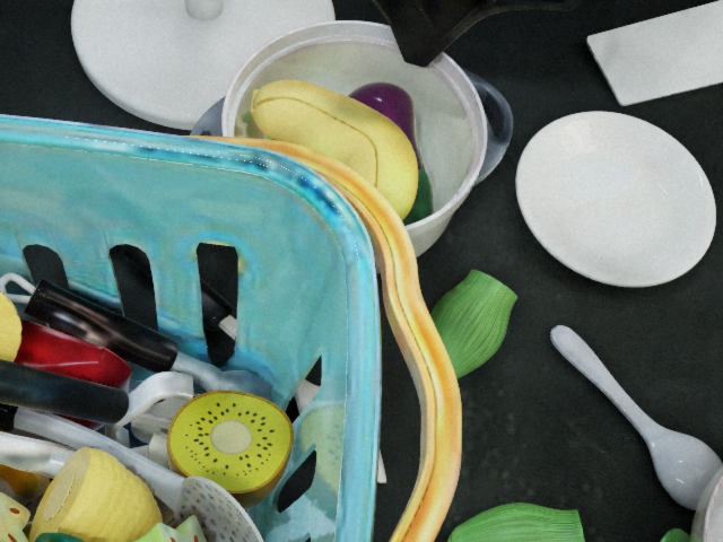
### closer to camera: the white toy spoon at x=684, y=453 or pixel x=282, y=174?
pixel x=282, y=174

### need distance the white toy spoon at x=684, y=453 to pixel x=58, y=219
I need it in centimeters.
27.2

### dist pixel x=353, y=148 to the black-handled utensil at x=141, y=343? I need it in centimeters.
11.9

### Please identify which of the white toy plate at x=653, y=213 and the black-handled utensil at x=141, y=343 is nearest the camera.
black-handled utensil

### Find how much deeper pixel x=559, y=363 is than pixel x=58, y=219 in this image. I need it in centimeters.
9.7

### Give the depth of pixel x=225, y=536 relative to the camera. I need it in centimeters.
29.1

